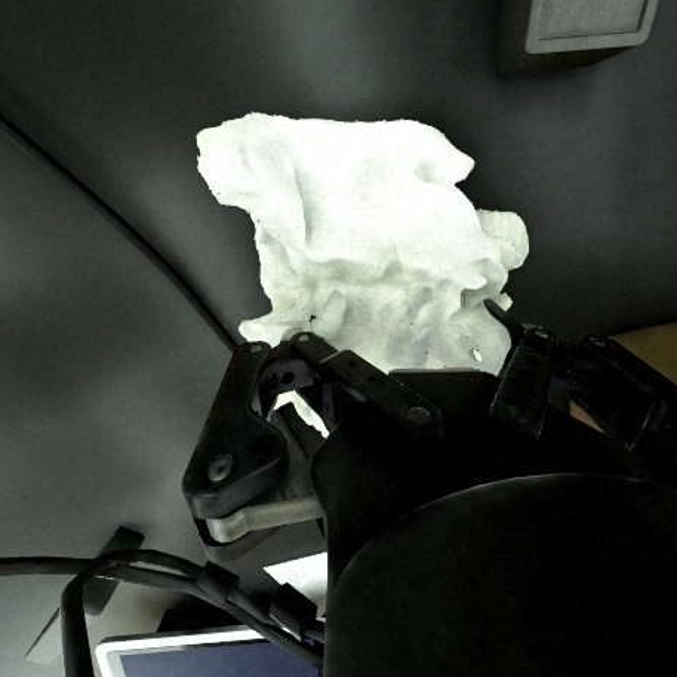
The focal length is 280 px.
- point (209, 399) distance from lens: 24.2 centimeters
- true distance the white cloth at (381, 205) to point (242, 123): 6.9 centimeters
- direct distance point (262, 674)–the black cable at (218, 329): 41.5 centimeters
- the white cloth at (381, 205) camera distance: 12.0 centimeters
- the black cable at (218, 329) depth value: 19.7 centimeters
